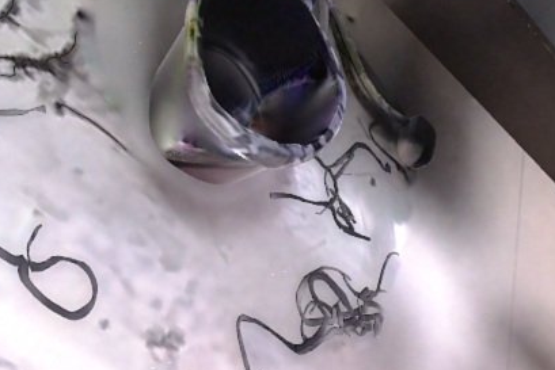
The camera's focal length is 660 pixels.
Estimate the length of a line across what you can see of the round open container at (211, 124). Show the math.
Actual size ~ 12.8 cm
Edge pixels: (171, 48), (341, 123)
Apparent size = sqrt((341 - 171)**2 + (123 - 48)**2) = 186 px
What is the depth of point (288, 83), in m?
0.503
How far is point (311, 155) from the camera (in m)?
0.444
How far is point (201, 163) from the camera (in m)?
0.444
